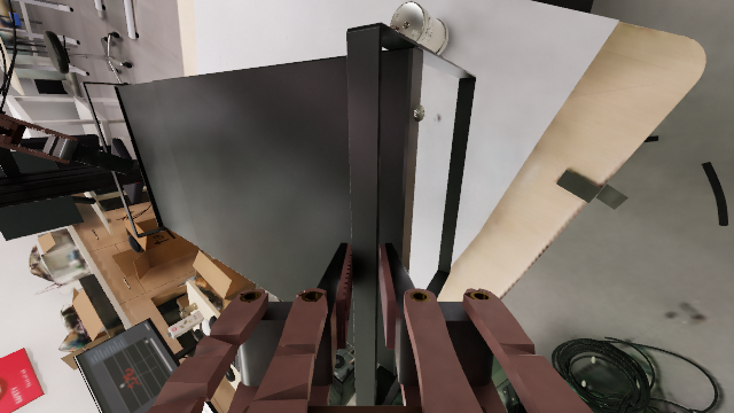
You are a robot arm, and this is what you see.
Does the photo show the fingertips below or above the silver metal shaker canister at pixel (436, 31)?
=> The fingertips appear below the silver metal shaker canister at pixel (436, 31) in the photo.
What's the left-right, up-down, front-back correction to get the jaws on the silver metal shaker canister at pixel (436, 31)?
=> The silver metal shaker canister at pixel (436, 31) is 0.080 m to the right, 0.199 m up and 0.197 m forward.
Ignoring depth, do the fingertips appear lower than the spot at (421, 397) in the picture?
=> No.
